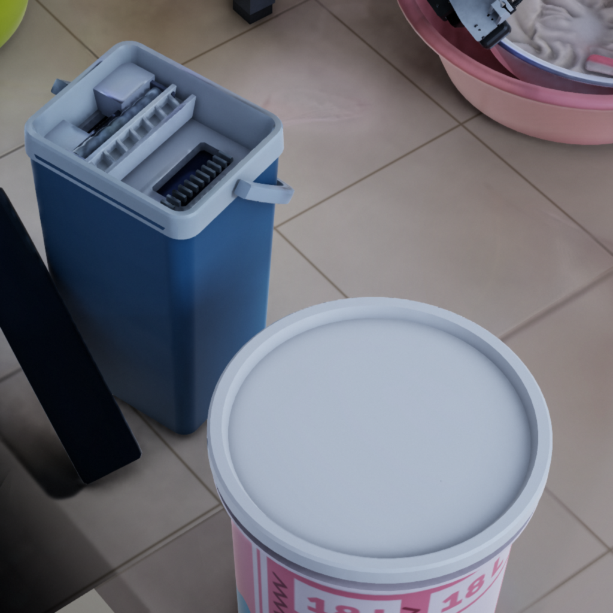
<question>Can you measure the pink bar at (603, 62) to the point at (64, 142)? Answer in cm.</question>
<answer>86</answer>
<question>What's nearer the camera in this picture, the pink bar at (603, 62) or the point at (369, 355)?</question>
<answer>point at (369, 355)</answer>
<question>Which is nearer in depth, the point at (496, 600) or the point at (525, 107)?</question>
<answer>point at (496, 600)</answer>
